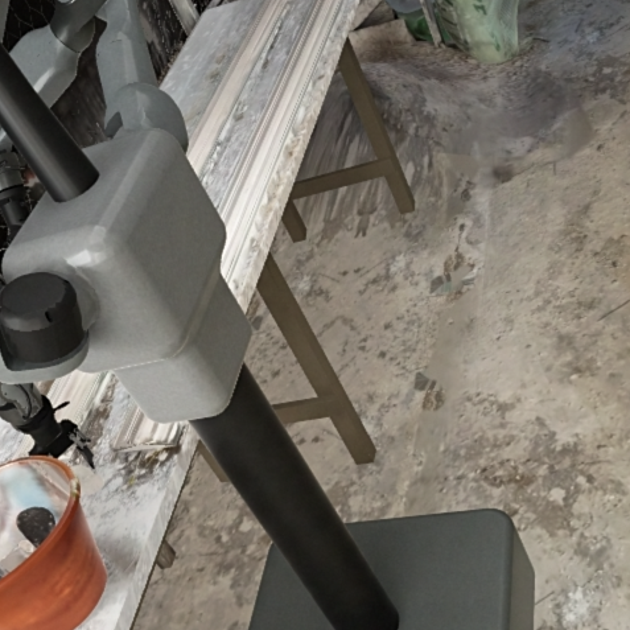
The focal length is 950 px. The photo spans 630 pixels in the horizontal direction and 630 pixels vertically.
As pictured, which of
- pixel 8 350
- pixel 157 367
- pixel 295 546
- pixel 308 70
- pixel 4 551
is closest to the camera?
pixel 8 350

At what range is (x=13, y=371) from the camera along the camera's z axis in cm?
117.5

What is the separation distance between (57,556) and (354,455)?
144.4cm

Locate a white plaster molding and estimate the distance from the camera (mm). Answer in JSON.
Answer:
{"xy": [219, 111], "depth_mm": 2663}

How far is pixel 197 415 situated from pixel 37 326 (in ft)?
1.179

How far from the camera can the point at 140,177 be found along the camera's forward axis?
1292 mm

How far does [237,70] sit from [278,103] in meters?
0.347

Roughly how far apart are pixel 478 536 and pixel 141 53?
1176 millimetres

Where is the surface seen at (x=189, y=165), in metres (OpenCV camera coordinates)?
(-0.183, -0.217, 1.402)

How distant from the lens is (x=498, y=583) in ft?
6.217

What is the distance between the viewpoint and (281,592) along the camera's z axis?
2.099 m

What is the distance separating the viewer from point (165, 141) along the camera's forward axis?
1.365m

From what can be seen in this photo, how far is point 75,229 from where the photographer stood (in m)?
1.214

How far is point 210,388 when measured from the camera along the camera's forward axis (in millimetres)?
1403

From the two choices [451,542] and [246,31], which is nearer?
[451,542]

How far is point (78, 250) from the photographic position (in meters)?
1.201

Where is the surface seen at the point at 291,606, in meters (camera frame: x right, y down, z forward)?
(-0.052, 0.640, 2.058)

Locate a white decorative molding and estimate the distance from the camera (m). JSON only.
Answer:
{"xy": [288, 94], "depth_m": 2.562}

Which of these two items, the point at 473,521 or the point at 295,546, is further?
the point at 473,521
